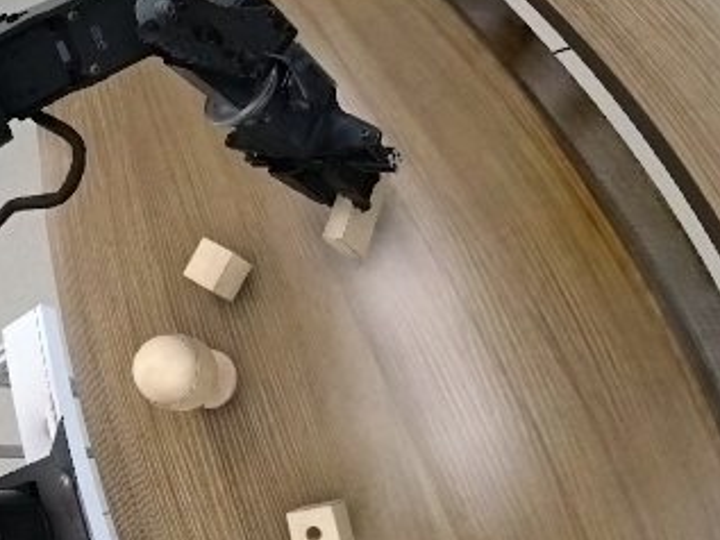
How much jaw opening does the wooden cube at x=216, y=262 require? Approximately 1.6 in.
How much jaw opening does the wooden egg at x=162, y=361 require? Approximately 1.5 in.
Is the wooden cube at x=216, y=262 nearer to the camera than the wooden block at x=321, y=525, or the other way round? The nearer one is the wooden block.
